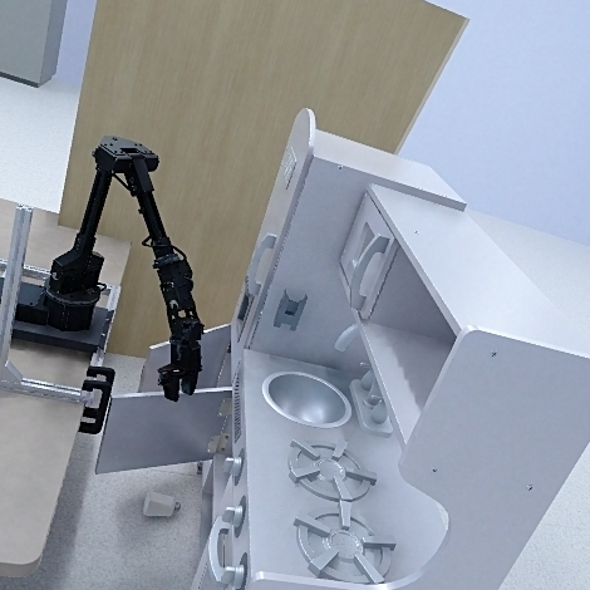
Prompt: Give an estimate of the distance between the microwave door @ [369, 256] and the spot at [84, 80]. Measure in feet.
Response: 3 feet

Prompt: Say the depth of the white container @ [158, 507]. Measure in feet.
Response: 5 feet

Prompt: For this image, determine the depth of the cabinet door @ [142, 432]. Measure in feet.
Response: 4 feet

